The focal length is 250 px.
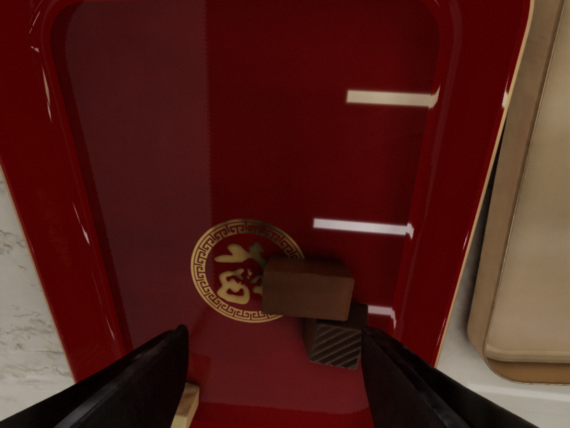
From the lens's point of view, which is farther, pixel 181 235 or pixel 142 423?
pixel 181 235

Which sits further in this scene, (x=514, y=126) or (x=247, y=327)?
(x=247, y=327)

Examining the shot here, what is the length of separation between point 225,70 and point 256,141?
27 millimetres

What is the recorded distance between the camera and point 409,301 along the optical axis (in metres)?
0.112

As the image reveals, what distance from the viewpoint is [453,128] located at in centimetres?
8.6

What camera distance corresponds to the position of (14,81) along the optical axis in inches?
3.49

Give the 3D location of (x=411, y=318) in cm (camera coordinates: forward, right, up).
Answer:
(11.2, 5.7, -4.8)

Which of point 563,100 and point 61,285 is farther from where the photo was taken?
point 61,285

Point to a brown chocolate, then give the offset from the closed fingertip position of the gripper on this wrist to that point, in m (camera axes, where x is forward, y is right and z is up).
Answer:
(309,277), offset (0.020, 0.013, 0.027)

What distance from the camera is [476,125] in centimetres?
7.8

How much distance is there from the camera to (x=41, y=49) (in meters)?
0.093

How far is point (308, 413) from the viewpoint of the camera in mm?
143

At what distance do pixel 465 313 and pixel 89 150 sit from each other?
186mm

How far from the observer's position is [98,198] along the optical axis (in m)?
0.110

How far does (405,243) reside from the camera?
0.106 m

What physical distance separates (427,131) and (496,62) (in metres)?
0.026

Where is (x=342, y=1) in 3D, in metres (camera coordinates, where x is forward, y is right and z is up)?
(0.081, 0.019, 0.070)

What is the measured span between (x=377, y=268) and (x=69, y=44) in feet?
0.495
